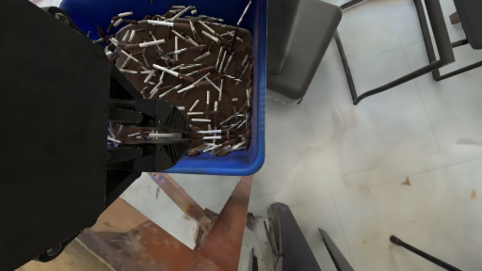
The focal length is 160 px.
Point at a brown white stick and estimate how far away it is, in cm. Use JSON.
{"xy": [133, 46], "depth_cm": 24.7}
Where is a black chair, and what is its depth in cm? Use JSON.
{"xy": [473, 36], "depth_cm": 44.6}
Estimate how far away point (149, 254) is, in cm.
15.7
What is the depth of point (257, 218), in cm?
91.5
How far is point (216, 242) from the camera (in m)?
0.233
